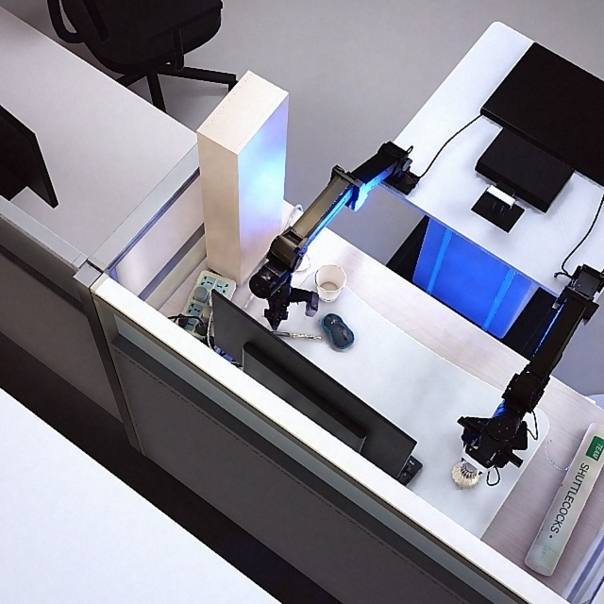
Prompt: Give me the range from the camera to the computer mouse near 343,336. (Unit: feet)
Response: 8.5

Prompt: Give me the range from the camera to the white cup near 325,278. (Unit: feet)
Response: 8.7

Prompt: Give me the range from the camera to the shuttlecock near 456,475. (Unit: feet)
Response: 8.1

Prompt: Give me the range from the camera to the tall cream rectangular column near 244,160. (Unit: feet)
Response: 7.3

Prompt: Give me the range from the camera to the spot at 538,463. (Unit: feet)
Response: 8.4

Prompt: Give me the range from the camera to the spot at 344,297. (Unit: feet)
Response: 8.7

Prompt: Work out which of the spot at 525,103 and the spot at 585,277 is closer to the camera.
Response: spot at 585,277

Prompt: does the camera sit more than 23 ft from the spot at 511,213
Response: No

